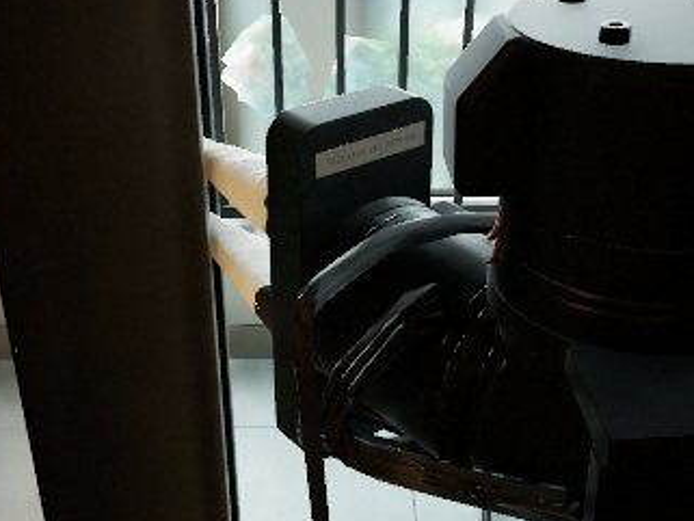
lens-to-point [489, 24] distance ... 18.2 centimeters
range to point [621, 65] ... 15.5 centimeters
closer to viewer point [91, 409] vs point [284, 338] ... point [284, 338]
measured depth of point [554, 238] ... 17.7 centimeters
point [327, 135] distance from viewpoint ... 25.1 centimeters
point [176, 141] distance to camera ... 31.3 centimeters
